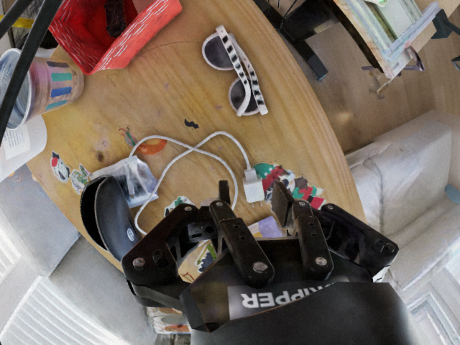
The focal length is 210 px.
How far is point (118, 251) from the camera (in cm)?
25.9
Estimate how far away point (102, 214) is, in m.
0.24
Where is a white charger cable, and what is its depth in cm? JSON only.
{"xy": [132, 152], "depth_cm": 27.3}
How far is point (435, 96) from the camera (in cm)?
105.7
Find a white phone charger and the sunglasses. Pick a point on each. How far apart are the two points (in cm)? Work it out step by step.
White phone charger: at (254, 195), depth ~ 29.0 cm
Sunglasses: at (230, 54), depth ~ 22.0 cm
Offset in the image plane ~ 17.3 cm
Depth offset = 29.0 - 22.0 = 7.0 cm
Total distance = sqrt(offset in the image plane**2 + depth offset**2) = sqrt(17.3**2 + 7.0**2) = 18.7 cm
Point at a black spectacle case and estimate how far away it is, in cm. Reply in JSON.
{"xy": [116, 215], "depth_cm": 25.6}
